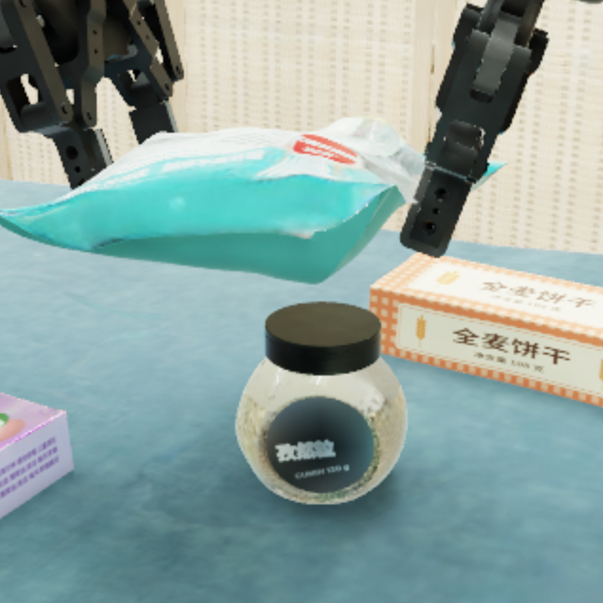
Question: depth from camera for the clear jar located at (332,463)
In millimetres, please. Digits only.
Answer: 567

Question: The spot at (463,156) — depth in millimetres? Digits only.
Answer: 419

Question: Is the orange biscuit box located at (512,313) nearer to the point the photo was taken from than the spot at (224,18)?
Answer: Yes

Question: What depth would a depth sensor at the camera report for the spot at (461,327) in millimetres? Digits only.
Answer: 731

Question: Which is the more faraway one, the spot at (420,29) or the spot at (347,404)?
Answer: spot at (420,29)

